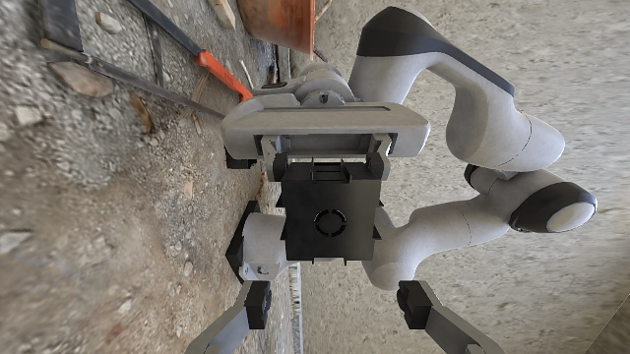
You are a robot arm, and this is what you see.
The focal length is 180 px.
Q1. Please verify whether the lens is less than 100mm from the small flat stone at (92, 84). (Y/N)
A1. N.

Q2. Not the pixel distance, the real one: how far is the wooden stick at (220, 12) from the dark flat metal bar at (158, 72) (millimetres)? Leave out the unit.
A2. 226

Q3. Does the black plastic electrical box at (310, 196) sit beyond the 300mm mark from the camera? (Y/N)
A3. N.

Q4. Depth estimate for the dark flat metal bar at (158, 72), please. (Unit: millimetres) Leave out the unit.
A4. 221

